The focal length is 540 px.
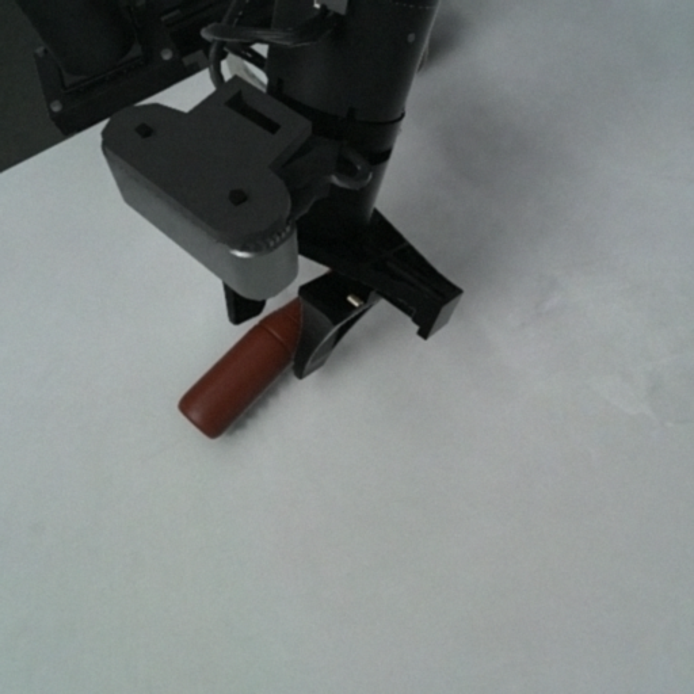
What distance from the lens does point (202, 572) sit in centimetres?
27.9

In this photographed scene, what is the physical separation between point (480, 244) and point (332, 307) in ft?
0.477

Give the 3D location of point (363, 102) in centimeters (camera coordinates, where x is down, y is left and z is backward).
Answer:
(-8.8, -0.6, -19.5)

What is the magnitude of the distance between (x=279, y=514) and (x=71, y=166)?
352 mm

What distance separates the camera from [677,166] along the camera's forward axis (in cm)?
34.0

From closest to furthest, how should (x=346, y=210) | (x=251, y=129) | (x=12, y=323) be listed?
(x=251, y=129), (x=346, y=210), (x=12, y=323)

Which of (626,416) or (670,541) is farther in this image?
(626,416)

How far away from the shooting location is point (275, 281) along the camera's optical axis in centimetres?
17.6

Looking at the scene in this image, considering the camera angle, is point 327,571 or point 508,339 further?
point 508,339

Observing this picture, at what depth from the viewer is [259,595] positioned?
269mm

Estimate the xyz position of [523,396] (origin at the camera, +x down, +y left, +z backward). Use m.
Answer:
(0.026, -0.094, -0.290)

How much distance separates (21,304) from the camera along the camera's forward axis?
1.286 feet

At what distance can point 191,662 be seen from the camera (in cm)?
26.1

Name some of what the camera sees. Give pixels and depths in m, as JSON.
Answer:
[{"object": "reddish-brown pestle", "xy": [251, 362], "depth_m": 0.297}]

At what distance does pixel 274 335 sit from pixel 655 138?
0.910ft

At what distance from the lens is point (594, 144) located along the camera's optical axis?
0.361m

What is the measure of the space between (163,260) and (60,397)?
11.4 cm

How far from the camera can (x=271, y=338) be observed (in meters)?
0.302
